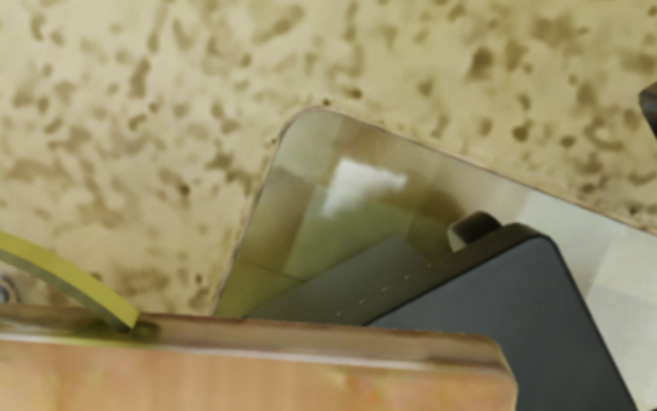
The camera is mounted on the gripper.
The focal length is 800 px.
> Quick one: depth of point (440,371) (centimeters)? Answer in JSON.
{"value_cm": 18.3}
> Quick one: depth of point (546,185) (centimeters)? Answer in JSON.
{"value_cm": 37.2}
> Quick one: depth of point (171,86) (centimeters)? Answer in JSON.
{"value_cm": 33.6}
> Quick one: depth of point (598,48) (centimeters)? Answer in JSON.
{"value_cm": 36.5}
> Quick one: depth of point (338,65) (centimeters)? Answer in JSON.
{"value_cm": 34.7}
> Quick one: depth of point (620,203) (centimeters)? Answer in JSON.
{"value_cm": 38.0}
